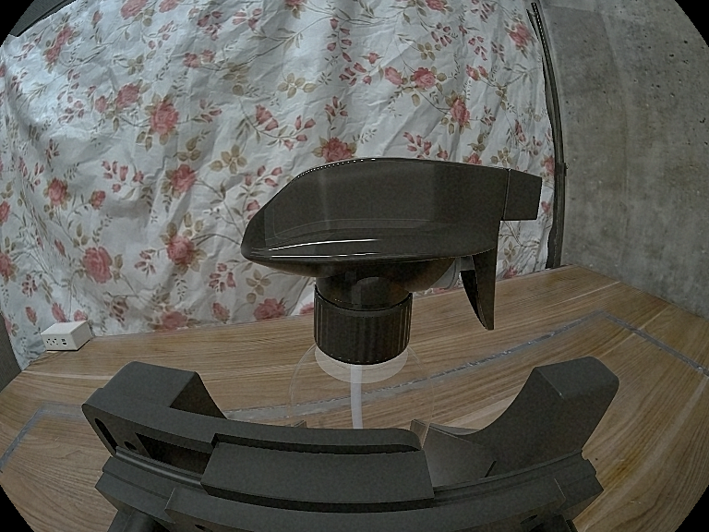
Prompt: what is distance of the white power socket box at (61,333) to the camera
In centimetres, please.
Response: 39.1 cm.

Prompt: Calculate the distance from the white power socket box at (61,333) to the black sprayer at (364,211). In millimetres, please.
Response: 754 mm.

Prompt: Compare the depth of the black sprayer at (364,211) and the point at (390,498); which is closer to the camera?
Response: The point at (390,498).

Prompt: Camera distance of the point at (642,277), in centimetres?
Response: 45.4 cm.

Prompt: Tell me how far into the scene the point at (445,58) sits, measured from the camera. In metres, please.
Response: 0.478 m.

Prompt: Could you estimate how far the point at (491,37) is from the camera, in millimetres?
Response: 487 mm.

